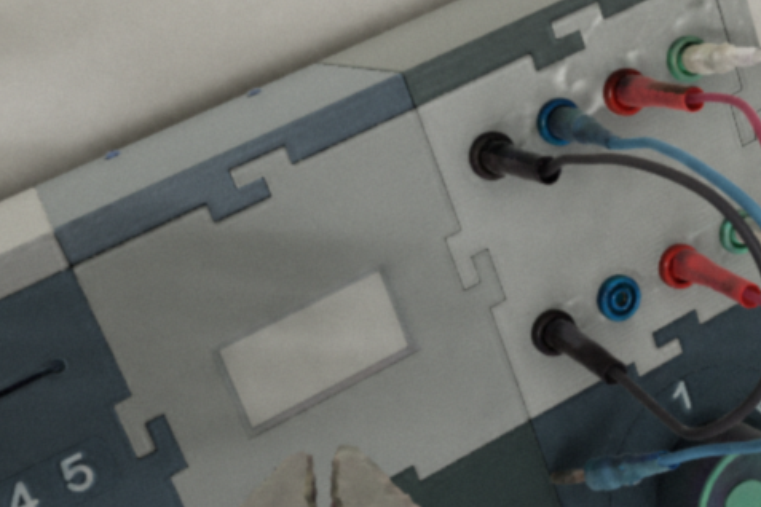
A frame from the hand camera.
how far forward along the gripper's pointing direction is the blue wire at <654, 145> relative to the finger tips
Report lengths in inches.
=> 4.6
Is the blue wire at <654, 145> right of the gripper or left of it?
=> right
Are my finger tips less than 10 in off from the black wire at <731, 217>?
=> Yes
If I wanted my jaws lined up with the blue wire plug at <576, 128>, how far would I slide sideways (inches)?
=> 2.7 right
